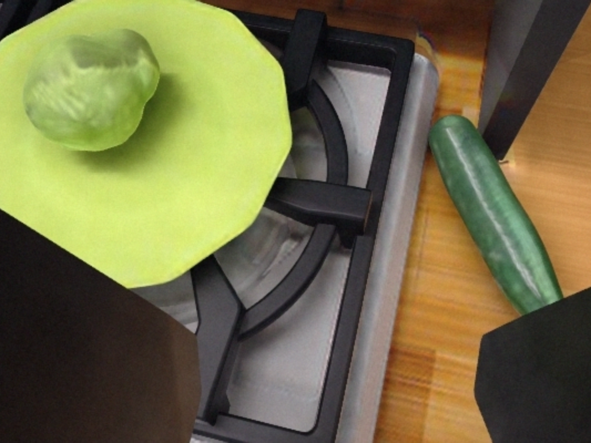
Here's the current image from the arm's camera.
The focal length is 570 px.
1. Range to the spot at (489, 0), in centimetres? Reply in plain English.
In camera coordinates, the spot at (489, 0) has a depth of 22.1 cm.
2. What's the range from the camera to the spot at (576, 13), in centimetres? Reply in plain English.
From the viewpoint of this photo, the spot at (576, 13) is 13.0 cm away.
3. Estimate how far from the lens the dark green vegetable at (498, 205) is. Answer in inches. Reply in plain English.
The dark green vegetable at (498, 205) sits 6.7 in from the camera.
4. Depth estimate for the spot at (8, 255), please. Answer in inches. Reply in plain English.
The estimated depth of the spot at (8, 255) from the camera is 1.4 in.
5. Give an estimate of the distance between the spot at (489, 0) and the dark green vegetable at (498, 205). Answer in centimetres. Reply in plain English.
distance from the spot at (489, 0) to the dark green vegetable at (498, 205) is roughly 9.7 cm
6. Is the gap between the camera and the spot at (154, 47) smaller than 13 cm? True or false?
False.
